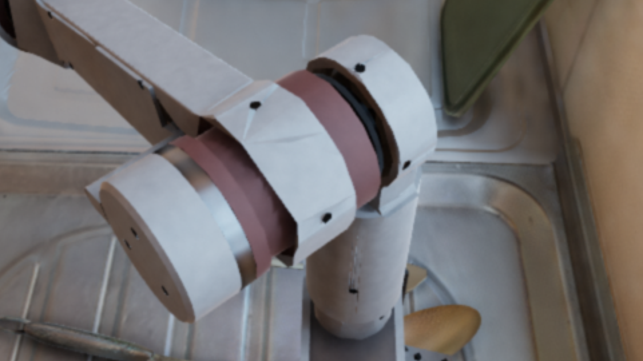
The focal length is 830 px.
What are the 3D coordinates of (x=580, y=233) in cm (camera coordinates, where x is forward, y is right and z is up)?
(62.0, 19.4, -3.9)

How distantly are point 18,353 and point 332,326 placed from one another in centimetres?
32.8

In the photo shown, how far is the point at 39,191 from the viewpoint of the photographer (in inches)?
26.28

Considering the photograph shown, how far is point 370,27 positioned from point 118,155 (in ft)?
0.914

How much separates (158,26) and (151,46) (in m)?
0.013

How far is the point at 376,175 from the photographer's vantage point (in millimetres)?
238

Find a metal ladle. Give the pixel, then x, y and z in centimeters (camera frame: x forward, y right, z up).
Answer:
(60, 333), at (57.5, -18.1, -10.6)

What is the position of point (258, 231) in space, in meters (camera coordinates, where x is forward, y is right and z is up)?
(0.219, -0.017, -0.014)

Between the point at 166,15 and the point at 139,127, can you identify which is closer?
the point at 139,127

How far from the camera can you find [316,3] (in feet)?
2.697

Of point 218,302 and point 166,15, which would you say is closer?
point 218,302

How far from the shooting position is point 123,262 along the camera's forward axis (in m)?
0.631

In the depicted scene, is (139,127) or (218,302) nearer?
(218,302)

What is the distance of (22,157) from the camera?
26.67 inches

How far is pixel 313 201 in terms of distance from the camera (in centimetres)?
22.3

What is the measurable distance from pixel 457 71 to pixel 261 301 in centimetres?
27.2

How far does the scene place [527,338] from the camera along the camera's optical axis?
60.2cm

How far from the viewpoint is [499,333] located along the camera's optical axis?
60.4cm
